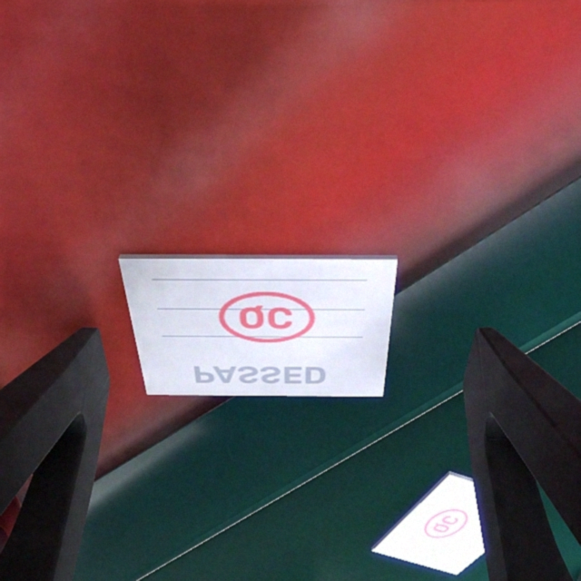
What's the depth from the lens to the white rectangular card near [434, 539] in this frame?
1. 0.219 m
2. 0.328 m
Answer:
1
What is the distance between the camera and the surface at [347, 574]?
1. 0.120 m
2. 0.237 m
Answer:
2
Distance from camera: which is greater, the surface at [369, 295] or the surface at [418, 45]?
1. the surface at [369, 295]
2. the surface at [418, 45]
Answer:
1
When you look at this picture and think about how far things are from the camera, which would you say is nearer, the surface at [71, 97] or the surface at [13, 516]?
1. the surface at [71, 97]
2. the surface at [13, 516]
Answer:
1
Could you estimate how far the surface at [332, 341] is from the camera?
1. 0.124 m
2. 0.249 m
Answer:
1
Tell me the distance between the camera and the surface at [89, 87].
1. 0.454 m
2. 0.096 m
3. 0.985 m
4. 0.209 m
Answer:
2
